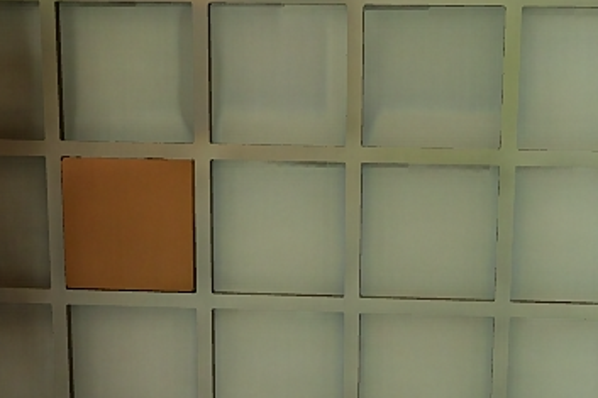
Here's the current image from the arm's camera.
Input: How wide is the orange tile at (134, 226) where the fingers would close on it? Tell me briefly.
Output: It measures about 2.6 cm.
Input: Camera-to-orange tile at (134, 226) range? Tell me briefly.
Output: 21.8 cm, roughly.
